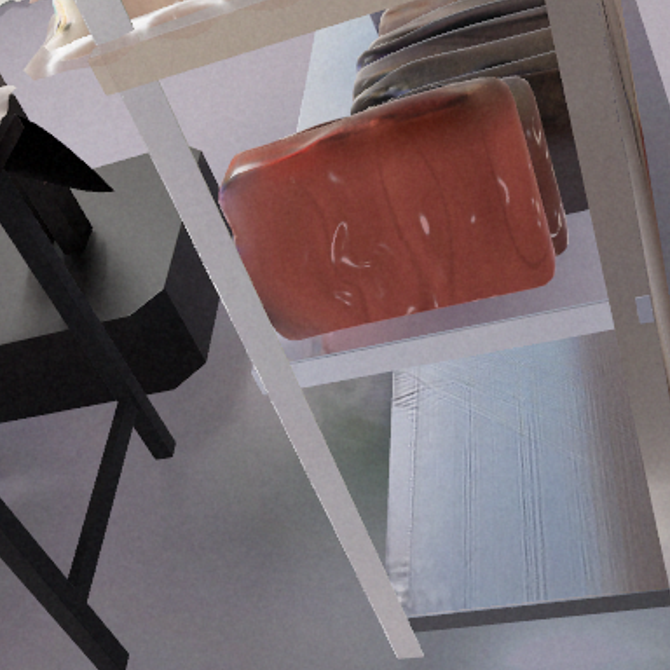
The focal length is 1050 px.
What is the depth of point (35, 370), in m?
2.15
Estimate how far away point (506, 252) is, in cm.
105.0
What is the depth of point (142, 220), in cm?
224.2
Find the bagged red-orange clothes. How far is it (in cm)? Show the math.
Location: (321, 215)
Edge pixels: (239, 253), (535, 175)
Size in pixels = √((535 - 239)² + (253 - 175)²) = 306 px
Actual size ≈ 29.8 cm
Distance from the camera = focal length · actual size / size in pixels = 1050 · 29.8 / 306 = 102.3 cm
